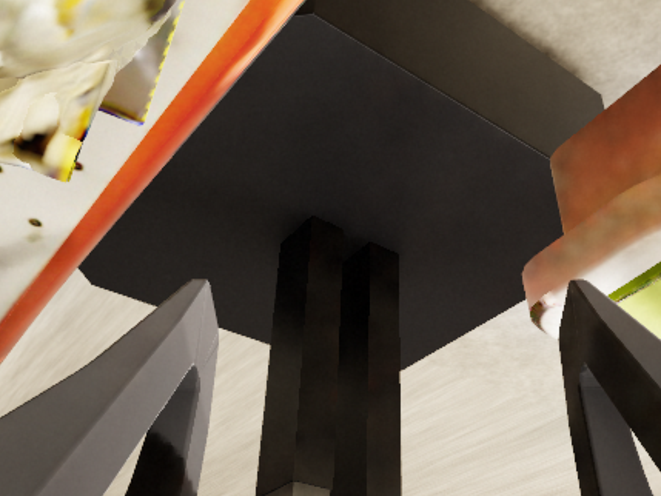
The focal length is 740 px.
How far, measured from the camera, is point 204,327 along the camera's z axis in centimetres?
12.4

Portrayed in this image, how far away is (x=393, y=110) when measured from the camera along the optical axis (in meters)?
0.817

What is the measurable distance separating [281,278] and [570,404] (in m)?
0.870

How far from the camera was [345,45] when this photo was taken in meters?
0.750

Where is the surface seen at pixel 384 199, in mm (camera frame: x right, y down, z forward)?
(69, -62, 942)

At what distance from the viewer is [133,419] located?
3.67 inches

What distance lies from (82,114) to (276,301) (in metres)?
0.835

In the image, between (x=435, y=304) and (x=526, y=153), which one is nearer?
(x=526, y=153)

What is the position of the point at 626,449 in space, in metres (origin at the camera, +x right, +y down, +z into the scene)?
(0.045, 0.031, 0.111)

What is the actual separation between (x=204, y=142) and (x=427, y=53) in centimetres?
27.5

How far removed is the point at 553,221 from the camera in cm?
96.1

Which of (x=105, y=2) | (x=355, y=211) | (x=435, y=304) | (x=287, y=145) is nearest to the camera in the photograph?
(x=105, y=2)

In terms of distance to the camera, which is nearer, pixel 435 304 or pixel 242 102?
pixel 242 102

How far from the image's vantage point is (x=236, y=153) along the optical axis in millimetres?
886

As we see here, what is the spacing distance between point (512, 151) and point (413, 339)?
0.464m

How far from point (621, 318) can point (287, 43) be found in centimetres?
68.8

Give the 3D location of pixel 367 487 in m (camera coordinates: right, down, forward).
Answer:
(0.041, 0.265, 0.817)

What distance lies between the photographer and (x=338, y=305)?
92.3cm

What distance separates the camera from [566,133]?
3.028ft

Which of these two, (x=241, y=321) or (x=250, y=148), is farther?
(x=241, y=321)

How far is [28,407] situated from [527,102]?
0.882 metres

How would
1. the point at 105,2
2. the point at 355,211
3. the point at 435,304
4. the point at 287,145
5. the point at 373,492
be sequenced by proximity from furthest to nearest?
the point at 435,304, the point at 355,211, the point at 287,145, the point at 373,492, the point at 105,2

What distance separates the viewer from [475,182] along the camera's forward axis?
2.976 feet
